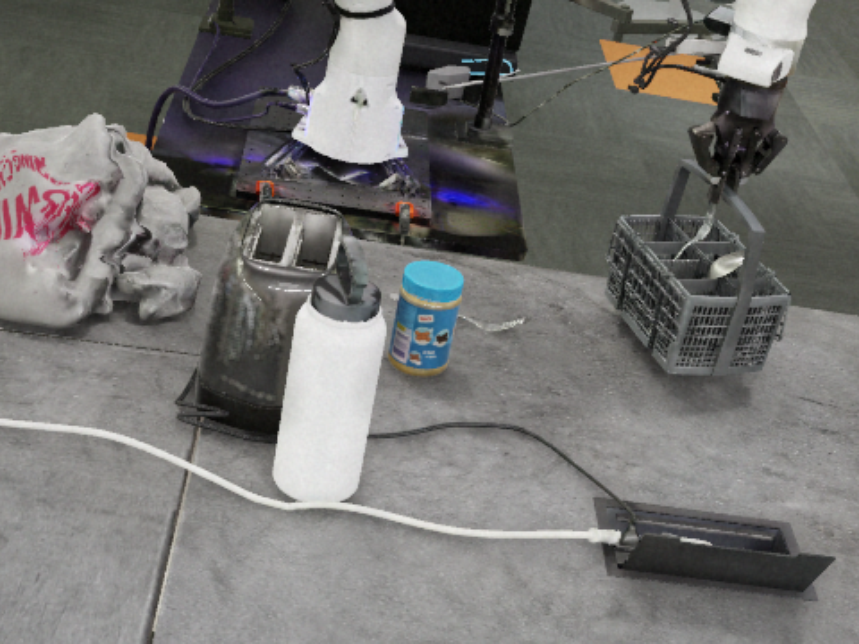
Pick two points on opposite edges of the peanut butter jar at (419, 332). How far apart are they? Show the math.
Real size ≈ 7.4 cm
Edges: (392, 327), (452, 338)
Size in the image = √((452 − 392)² + (338 − 327)²) = 61 px
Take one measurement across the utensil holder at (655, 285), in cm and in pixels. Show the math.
Real size ≈ 25.9 cm
Edges: (646, 214), (765, 362)
Size in the image = √((765 − 646)² + (362 − 214)²) = 190 px
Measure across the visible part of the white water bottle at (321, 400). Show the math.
Real size ≈ 9.0 cm
Edges: (284, 394), (372, 409)
Size in the image = √((372 − 284)² + (409 − 394)²) = 89 px
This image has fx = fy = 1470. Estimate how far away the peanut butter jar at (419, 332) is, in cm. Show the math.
Depth = focal length × real size ÷ size in the image = 1470 × 7.4 ÷ 61 = 178.3 cm
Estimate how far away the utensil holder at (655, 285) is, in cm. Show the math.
Depth = focal length × real size ÷ size in the image = 1470 × 25.9 ÷ 190 = 200.4 cm
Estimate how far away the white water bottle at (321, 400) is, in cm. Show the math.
Depth = focal length × real size ÷ size in the image = 1470 × 9.0 ÷ 89 = 148.7 cm
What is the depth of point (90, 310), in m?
1.728
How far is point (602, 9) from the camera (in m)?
2.414
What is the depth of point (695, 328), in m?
1.829
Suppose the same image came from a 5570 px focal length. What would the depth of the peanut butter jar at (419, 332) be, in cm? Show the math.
Depth = focal length × real size ÷ size in the image = 5570 × 7.4 ÷ 61 = 675.7 cm
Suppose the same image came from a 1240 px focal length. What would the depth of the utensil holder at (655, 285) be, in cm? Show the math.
Depth = focal length × real size ÷ size in the image = 1240 × 25.9 ÷ 190 = 169.0 cm
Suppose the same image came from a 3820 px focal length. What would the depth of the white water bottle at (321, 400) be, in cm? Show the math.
Depth = focal length × real size ÷ size in the image = 3820 × 9.0 ÷ 89 = 386.3 cm
